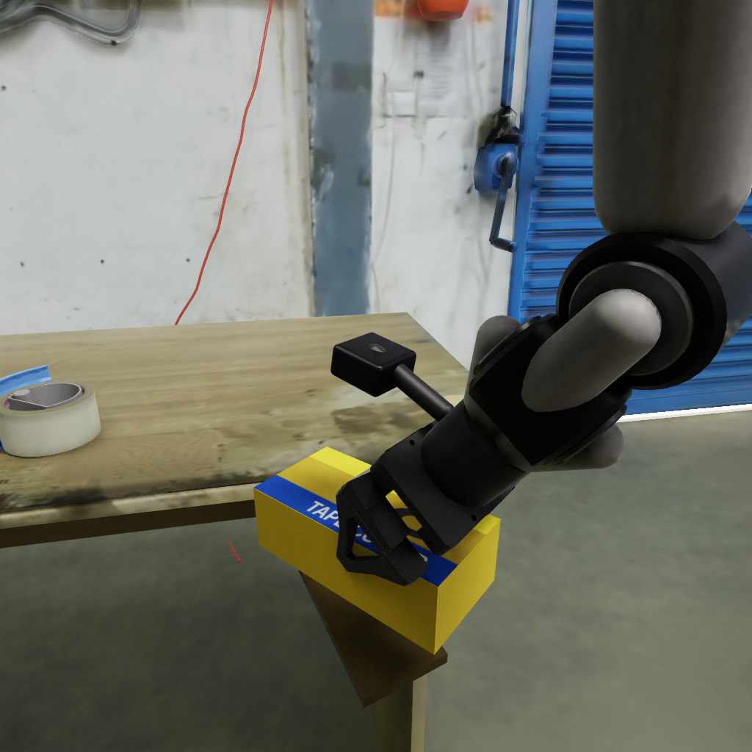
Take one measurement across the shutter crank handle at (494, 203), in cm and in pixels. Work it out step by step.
Physical size ≈ 34.4 cm
Endpoints: (494, 247), (496, 143)
Size in pixels = √((496 − 494)² + (247 − 143)²) = 104 px
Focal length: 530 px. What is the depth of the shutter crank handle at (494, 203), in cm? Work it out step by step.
Depth = focal length × physical size / size in pixels = 530 × 34.4 / 104 = 175.3 cm
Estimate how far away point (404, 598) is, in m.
0.338
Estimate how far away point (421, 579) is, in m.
0.322
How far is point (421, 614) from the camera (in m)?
0.332
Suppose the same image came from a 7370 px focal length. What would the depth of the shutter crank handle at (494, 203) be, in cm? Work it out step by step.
Depth = focal length × physical size / size in pixels = 7370 × 34.4 / 104 = 2437.8 cm
